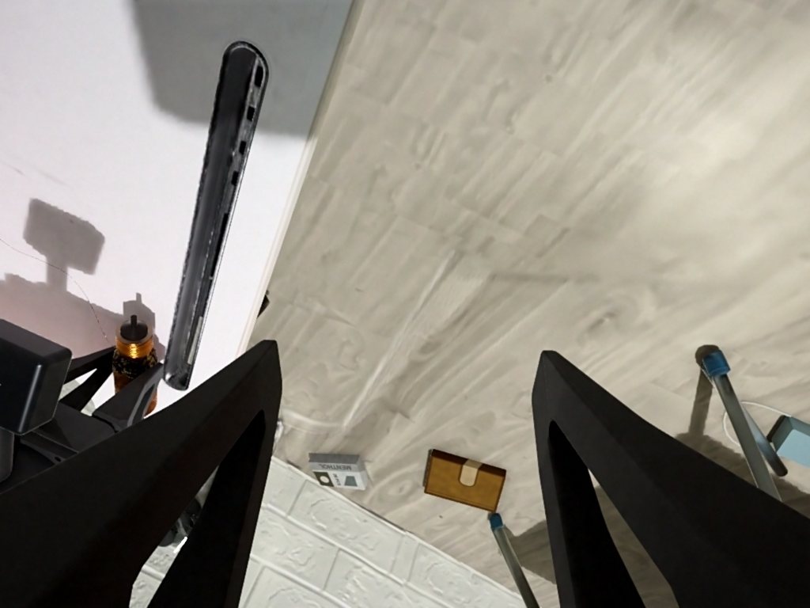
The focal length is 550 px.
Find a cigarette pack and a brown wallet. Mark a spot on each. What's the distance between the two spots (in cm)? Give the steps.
Cigarette pack: pixel (339, 469), depth ≈ 88.8 cm
Brown wallet: pixel (473, 480), depth ≈ 82.3 cm
Offset in the image plane ≈ 20.8 cm
Depth offset = 88.8 - 82.3 = 6.5 cm
Straight-line distance = sqrt(offset in the image plane^2 + depth offset^2) = sqrt(20.8^2 + 6.5^2) = 21.8 cm
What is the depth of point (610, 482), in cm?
7.8
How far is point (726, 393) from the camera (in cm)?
57.9
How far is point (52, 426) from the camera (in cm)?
31.0
